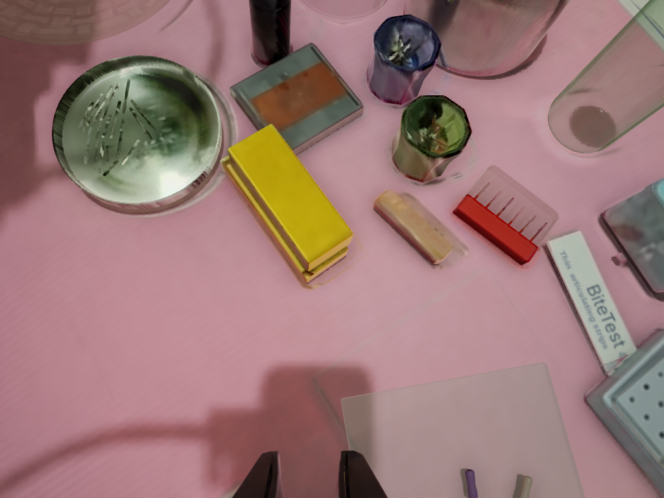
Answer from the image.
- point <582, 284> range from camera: 0.213 m
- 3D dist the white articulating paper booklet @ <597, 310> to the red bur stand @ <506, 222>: 0.057 m
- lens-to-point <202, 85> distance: 0.216 m
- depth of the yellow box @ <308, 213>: 0.188 m
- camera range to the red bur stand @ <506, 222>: 0.213 m
